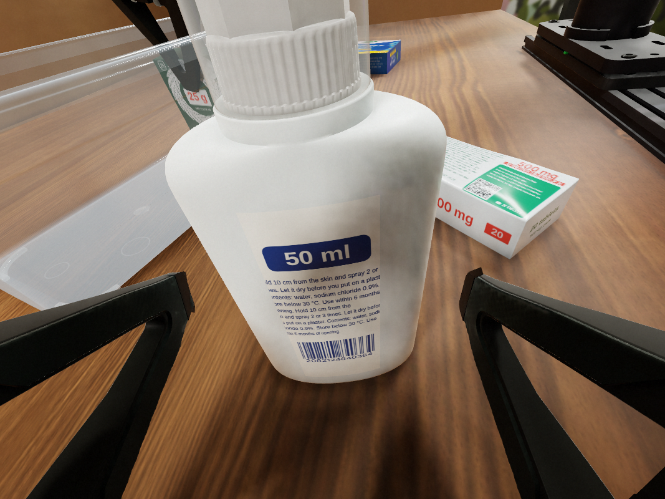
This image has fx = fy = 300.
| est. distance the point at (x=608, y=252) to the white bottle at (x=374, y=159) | 16.3 cm |
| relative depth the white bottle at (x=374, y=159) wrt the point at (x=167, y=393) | -6.9 cm |
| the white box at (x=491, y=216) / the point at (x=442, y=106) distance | 21.4 cm |
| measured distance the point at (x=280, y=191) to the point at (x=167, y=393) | 11.3 cm |
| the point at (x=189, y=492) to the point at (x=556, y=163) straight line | 27.3 cm |
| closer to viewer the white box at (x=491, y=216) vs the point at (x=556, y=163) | the white box at (x=491, y=216) |
